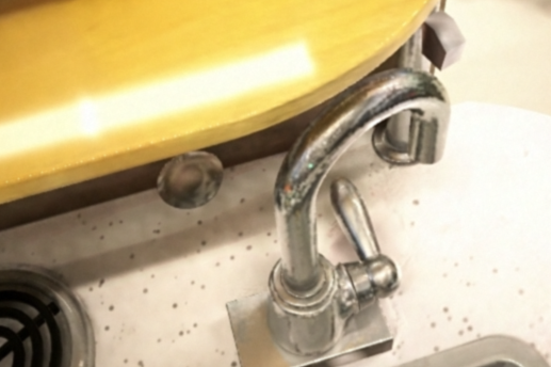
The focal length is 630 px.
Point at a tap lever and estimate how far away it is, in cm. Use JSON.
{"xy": [359, 227], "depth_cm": 37.3}
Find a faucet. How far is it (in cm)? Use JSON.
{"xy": [360, 116], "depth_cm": 25.6}
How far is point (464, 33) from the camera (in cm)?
133.2
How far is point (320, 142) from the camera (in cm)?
25.6
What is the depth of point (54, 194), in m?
0.448
